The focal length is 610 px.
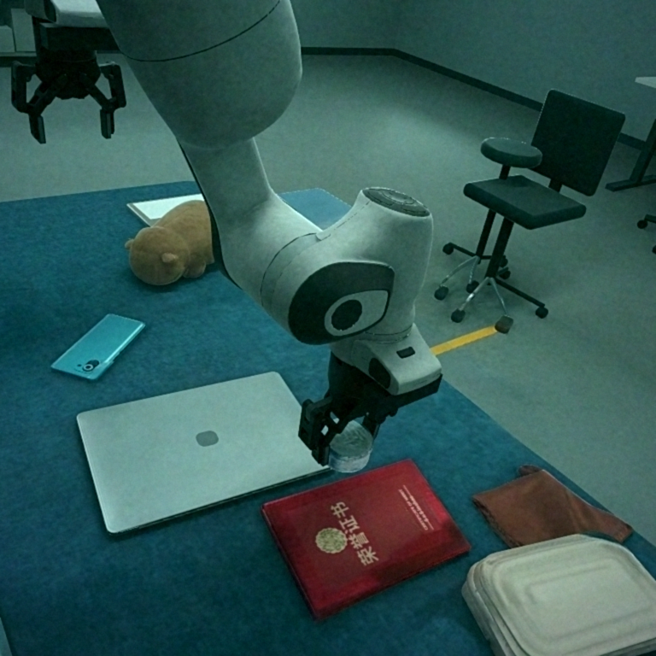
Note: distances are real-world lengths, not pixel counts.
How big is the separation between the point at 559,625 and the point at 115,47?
2.825ft

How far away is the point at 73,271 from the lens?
1.166 m

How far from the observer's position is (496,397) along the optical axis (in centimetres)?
219.8

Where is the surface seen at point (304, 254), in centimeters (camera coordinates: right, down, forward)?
(-2.1, -6.5, 53.5)

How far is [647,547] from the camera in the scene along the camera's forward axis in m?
0.809

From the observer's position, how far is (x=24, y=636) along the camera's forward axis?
0.606 metres

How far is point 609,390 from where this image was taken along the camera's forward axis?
232.9 cm

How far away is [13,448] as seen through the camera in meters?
0.798

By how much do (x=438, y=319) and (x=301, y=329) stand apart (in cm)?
209.8

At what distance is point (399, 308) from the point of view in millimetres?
610

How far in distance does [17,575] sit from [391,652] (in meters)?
0.409

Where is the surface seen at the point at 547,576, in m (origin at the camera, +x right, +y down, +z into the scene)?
(0.254, 0.288, 0.705)

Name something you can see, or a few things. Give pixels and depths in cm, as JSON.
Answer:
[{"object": "lidded food box", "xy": [469, 594], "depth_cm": 69.9}, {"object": "light blue smartphone", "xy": [93, 358], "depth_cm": 95.4}, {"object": "brown plush toy", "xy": [169, 255], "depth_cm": 111.0}, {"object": "red certificate folder", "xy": [354, 565], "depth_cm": 71.2}, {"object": "silver laptop", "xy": [201, 459], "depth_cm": 80.6}]

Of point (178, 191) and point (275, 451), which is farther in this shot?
point (178, 191)

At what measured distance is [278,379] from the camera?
3.162 feet

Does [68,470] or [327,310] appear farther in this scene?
[68,470]

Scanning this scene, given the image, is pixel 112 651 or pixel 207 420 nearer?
pixel 112 651

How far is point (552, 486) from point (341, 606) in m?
0.365
